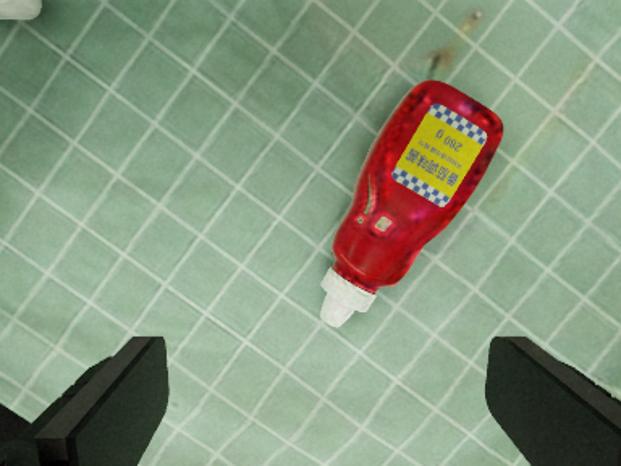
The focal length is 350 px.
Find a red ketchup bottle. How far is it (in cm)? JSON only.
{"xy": [377, 235], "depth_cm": 23.0}
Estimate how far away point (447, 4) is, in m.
0.259
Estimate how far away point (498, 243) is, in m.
0.277
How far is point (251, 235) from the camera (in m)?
0.275
